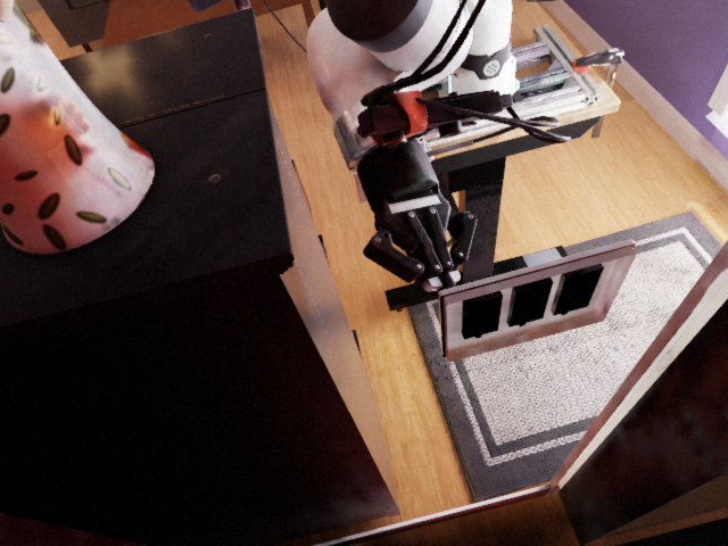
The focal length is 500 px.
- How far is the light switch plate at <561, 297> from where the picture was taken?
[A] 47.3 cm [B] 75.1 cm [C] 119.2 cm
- A
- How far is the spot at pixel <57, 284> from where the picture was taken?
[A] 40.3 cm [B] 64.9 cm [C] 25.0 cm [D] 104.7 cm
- A
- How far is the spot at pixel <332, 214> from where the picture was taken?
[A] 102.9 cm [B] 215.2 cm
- B
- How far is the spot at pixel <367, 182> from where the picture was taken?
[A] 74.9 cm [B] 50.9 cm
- B
